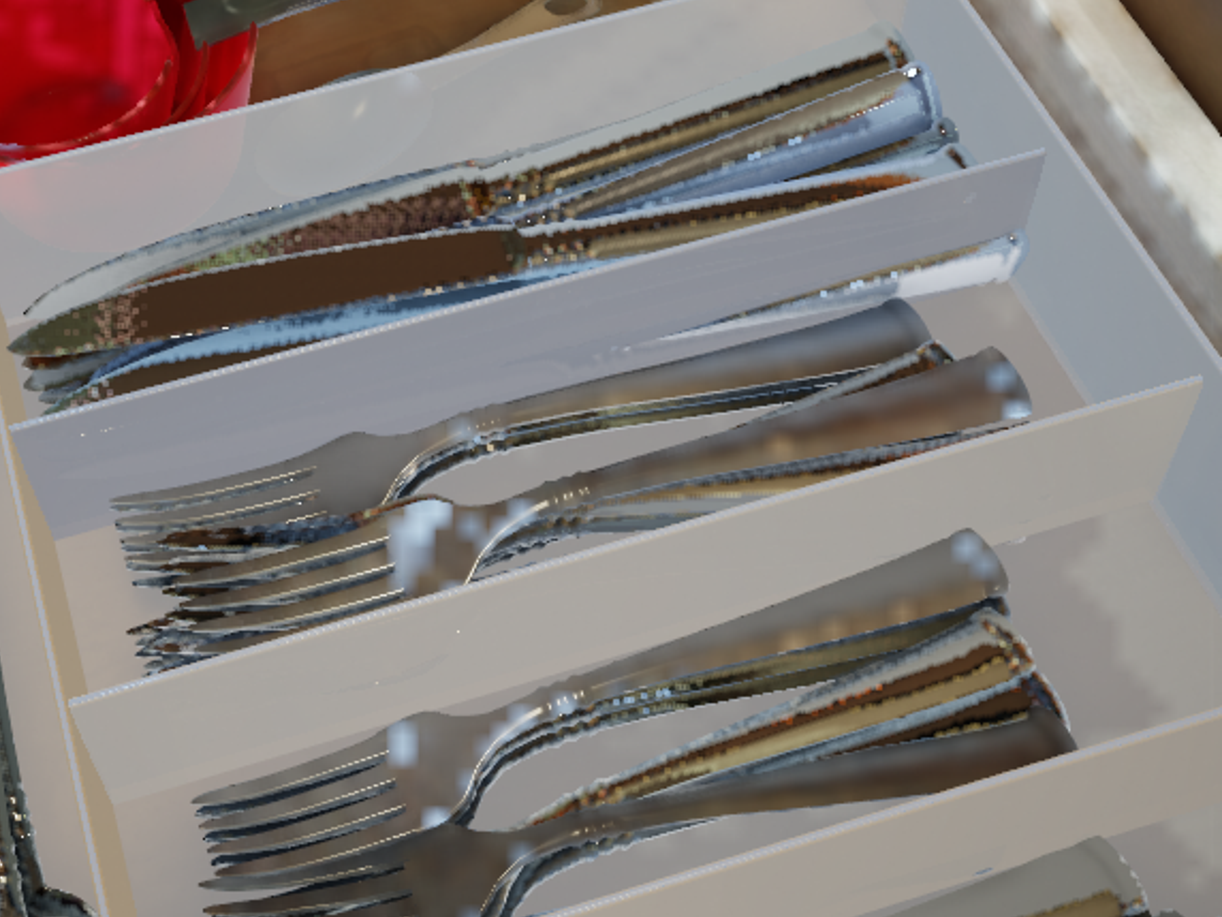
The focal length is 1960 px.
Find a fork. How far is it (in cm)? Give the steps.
Position in the image: (417, 546)
Endpoints: (214, 609), (1018, 375)
Size in pixels = sqrt((1018 - 214)**2 + (609 - 375)**2) = 837 px
Real size ~ 18.7 cm
Distance from the camera = focal length * real size / size in pixels = 1960 * 18.7 / 837 = 43.8 cm
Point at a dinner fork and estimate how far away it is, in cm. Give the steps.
Position in the image: (894, 328)
Endpoints: (161, 525), (920, 316)
Size in pixels = sqrt((920 - 161)**2 + (525 - 316)**2) = 787 px
Real size ~ 18.5 cm
Distance from the camera = focal length * real size / size in pixels = 1960 * 18.5 / 787 = 46.1 cm
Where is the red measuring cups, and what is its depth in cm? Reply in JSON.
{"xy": [67, 75], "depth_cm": 52.5}
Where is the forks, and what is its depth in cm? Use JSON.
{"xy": [926, 588], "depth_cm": 41.6}
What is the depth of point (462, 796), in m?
0.39
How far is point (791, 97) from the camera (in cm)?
49.2
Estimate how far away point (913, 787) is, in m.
0.39
